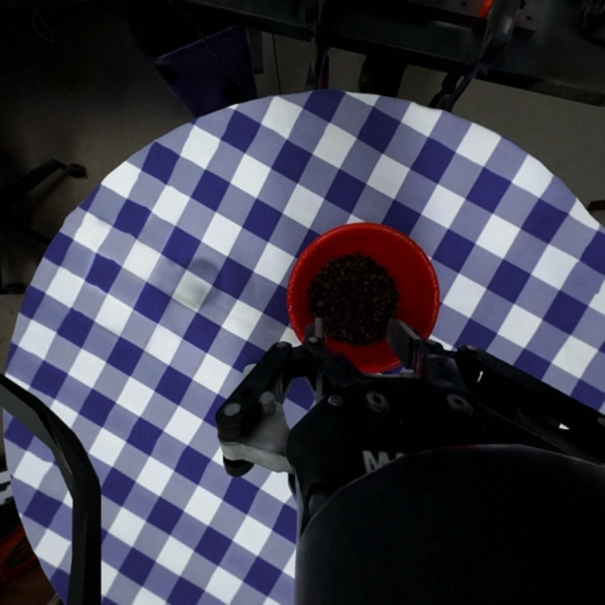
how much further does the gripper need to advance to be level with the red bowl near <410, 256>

3.1 inches

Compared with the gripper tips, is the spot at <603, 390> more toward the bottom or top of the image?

Bottom

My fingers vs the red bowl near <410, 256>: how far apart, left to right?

Right: 2.9 inches

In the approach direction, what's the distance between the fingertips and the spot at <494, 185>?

6.1 inches

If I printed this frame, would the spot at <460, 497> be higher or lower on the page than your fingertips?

Lower

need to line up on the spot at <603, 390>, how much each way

Right: 13.6 inches and down: 4.7 inches

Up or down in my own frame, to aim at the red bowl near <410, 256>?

Up

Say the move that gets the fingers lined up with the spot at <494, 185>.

Right: 7.7 inches and up: 5.2 inches

